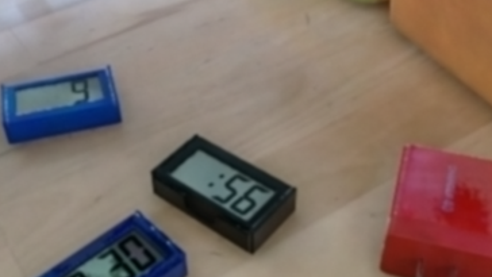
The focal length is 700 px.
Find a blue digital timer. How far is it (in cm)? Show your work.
Location: (87, 106)
Edge pixels: (1, 115), (117, 94)
Size in the image = sqrt((117 - 1)^2 + (115 - 94)^2) = 118 px
Real size ≈ 6.0 cm
Distance = focal length * real size / size in the image = 700 * 6.0 / 118 = 35.6 cm
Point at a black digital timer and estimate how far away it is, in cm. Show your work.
Location: (207, 180)
Edge pixels: (168, 155), (280, 225)
Size in the image = sqrt((280 - 168)^2 + (225 - 155)^2) = 132 px
Real size ≈ 6.3 cm
Distance = focal length * real size / size in the image = 700 * 6.3 / 132 = 33.4 cm
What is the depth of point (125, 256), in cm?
29.2
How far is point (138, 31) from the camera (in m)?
0.44
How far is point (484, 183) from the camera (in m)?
0.30
